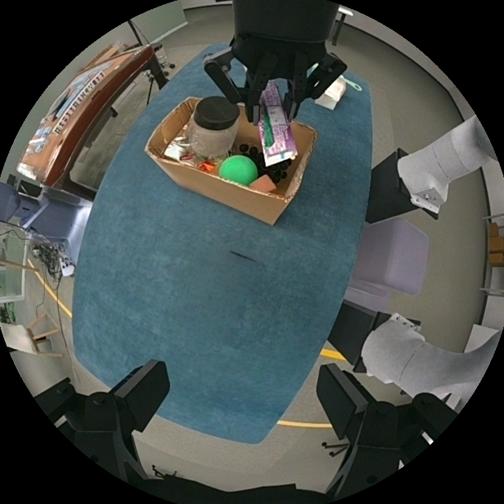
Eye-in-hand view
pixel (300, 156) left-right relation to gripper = right
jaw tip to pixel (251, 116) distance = 24.0 cm
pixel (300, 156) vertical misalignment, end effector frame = 25.3 cm up
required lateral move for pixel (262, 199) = right
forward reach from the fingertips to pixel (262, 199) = 14.4 cm
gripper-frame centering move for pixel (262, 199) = 1.9 cm right, 14.3 cm up
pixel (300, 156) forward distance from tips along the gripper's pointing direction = 20.0 cm
